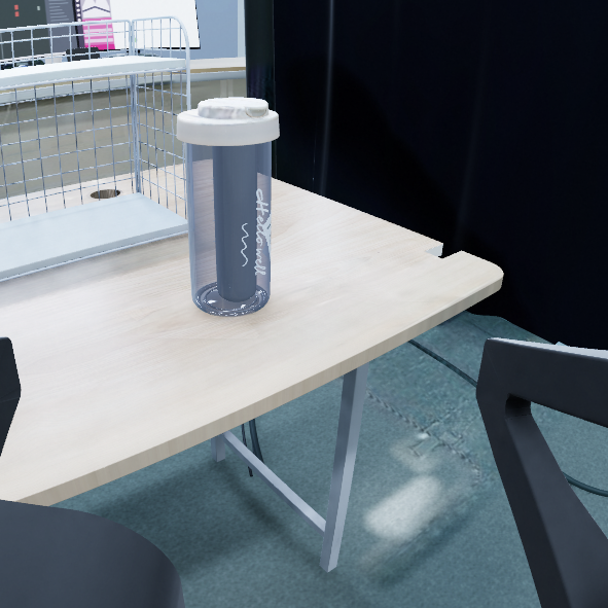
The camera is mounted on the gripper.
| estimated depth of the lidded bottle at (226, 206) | 409 mm. |
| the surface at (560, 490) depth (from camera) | 87 mm. |
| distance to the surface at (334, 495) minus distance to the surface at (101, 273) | 311 mm. |
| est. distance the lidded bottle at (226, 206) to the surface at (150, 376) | 142 mm. |
